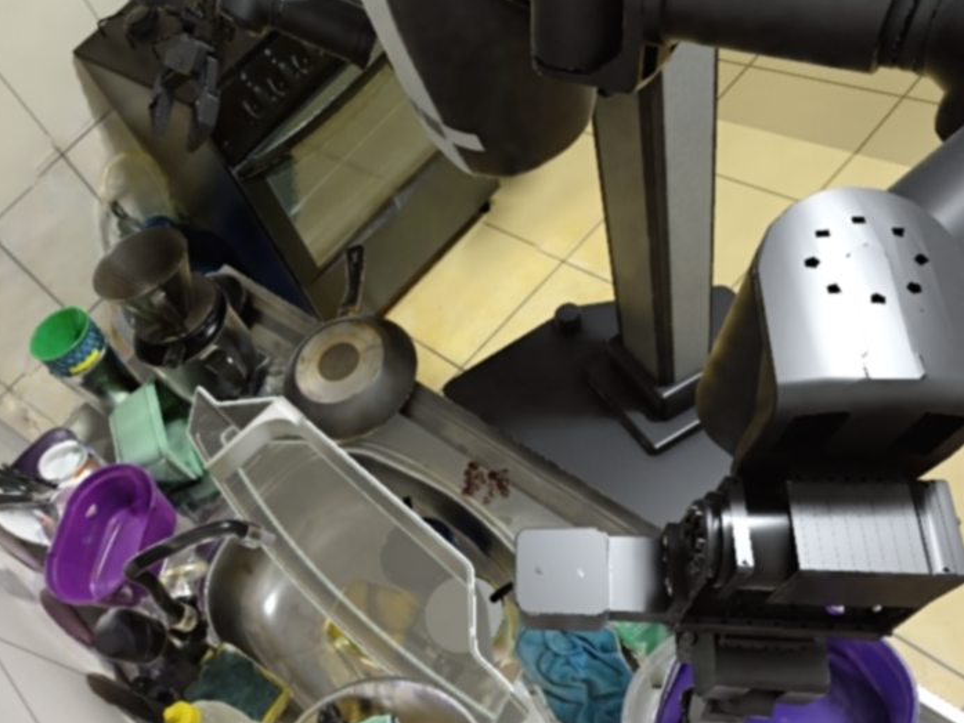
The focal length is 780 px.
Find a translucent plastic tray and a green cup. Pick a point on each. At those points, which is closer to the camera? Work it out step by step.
Translucent plastic tray: pixel (392, 604), depth ≈ 92.0 cm
Green cup: pixel (75, 333), depth ≈ 114.7 cm
Compare the depths: 92.0 < 114.7
Answer: translucent plastic tray
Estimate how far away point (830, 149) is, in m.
2.01
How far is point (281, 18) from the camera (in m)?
1.12
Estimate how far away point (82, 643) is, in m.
0.99
